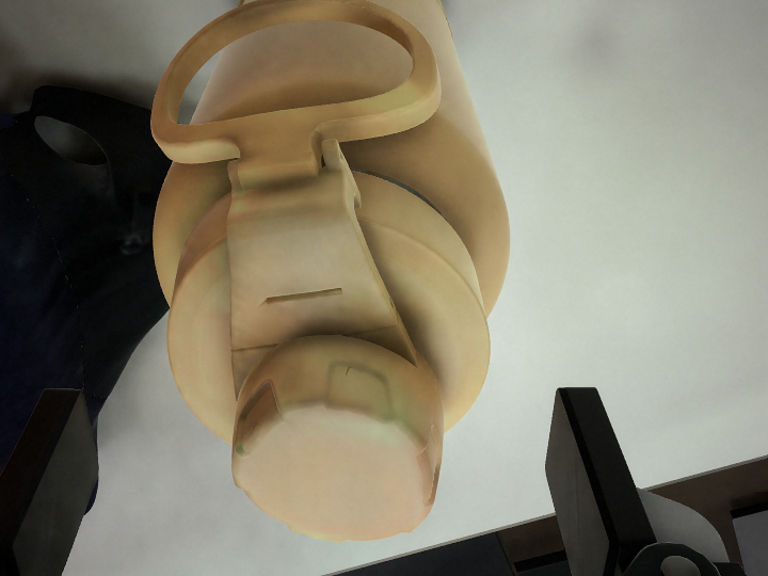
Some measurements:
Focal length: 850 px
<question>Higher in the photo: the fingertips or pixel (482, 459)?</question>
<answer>the fingertips</answer>
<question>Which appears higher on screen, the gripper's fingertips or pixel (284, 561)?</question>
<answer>the gripper's fingertips</answer>
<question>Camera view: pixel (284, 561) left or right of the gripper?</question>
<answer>left</answer>
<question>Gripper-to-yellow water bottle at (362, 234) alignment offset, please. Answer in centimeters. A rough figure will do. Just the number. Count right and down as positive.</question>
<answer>(+1, -3)</answer>
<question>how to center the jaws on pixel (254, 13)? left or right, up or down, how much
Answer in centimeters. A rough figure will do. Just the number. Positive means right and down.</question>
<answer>(-2, -6)</answer>
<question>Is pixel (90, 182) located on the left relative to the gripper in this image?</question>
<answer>yes</answer>
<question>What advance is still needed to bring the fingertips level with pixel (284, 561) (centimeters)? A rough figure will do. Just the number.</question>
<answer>25</answer>
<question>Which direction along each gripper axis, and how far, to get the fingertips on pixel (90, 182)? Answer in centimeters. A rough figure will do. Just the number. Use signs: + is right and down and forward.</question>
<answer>(-12, +6, +22)</answer>
